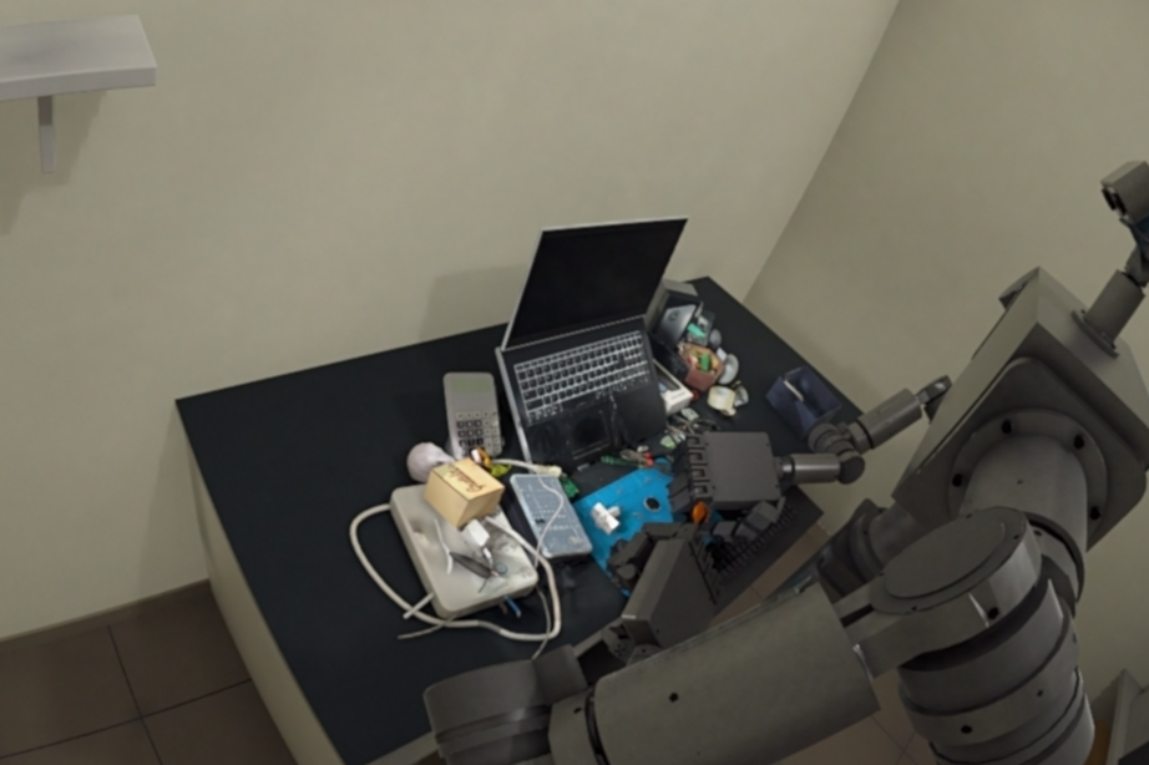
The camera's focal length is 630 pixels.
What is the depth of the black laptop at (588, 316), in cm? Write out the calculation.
True size ≈ 44.1 cm
Edge pixels: (573, 469), (598, 223)
Size in pixels = √((598 - 573)² + (469 - 223)²) = 247 px
Depth = focal length · true size / size in pixels = 630 · 44.1 / 247 = 112.5 cm
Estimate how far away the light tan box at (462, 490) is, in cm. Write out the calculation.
True size ≈ 10.4 cm
Edge pixels: (438, 466), (487, 514)
Size in pixels = √((487 - 438)² + (514 - 466)²) = 69 px
Depth = focal length · true size / size in pixels = 630 · 10.4 / 69 = 95.0 cm
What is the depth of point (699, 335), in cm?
151.0
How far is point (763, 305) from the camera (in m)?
2.22
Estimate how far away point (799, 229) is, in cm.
204.9
